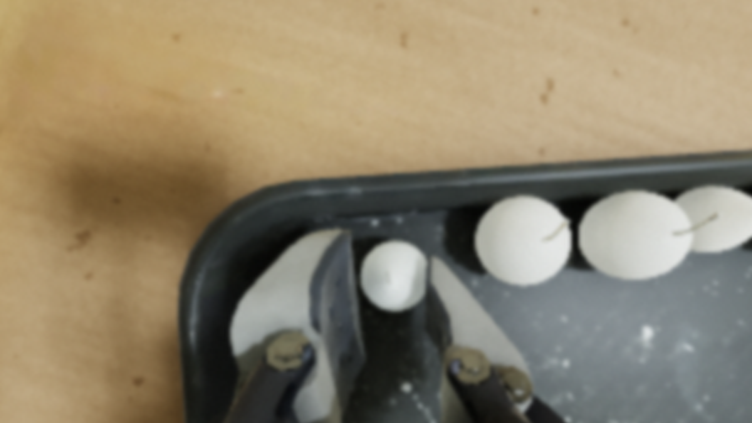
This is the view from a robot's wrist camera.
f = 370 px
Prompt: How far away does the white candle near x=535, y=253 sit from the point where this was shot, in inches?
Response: about 4 in

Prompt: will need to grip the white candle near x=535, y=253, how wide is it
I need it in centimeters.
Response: about 3 cm

